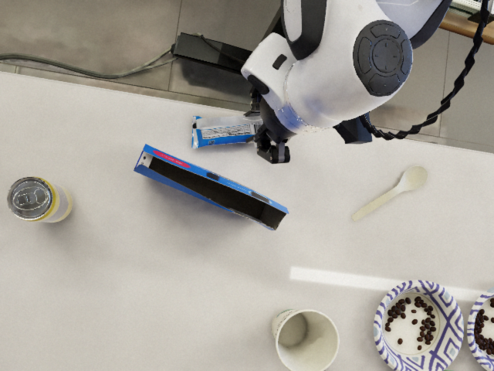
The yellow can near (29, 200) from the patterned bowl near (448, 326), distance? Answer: 66 centimetres or so.
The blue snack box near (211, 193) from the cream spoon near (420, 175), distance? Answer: 35 centimetres or so.
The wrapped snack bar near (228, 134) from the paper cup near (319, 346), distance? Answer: 34 centimetres or so.
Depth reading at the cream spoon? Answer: Roughly 89 centimetres.
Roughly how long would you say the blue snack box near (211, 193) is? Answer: It's 21 centimetres long.
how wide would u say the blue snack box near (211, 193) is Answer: Probably around 4 centimetres.
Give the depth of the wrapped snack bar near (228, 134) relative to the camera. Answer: 83 centimetres from the camera.
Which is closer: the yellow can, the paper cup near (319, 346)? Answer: Going with the yellow can.
